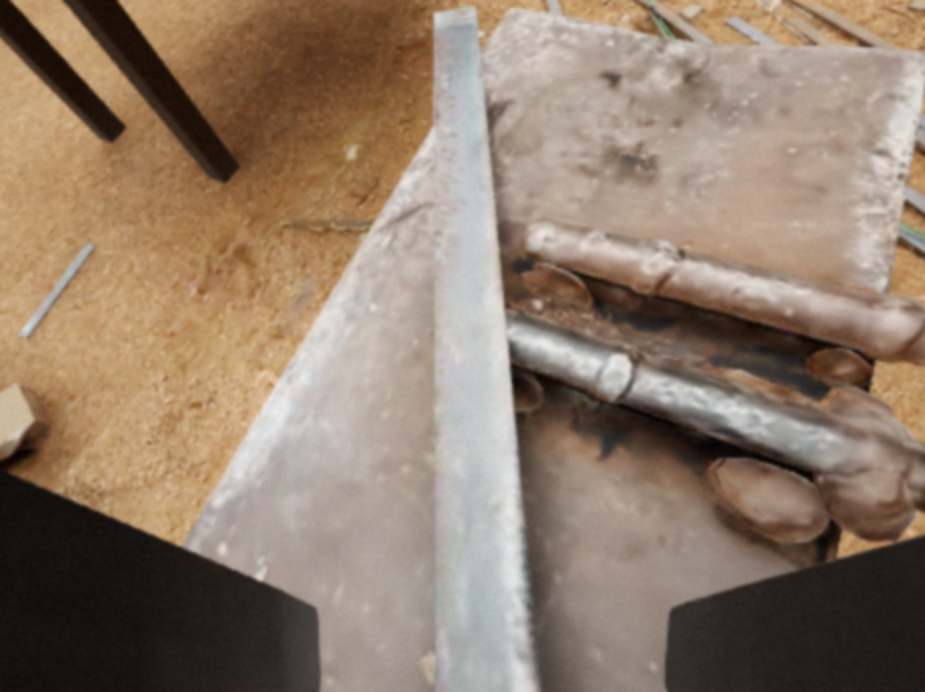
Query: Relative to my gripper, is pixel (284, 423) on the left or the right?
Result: Left.
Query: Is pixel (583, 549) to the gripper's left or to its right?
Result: Right.
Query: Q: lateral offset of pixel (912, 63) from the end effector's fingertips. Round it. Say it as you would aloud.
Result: Right: fourteen centimetres.
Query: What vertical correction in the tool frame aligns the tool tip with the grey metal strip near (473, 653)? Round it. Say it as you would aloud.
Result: Down: two centimetres.
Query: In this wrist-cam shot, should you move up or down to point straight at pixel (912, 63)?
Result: Up.
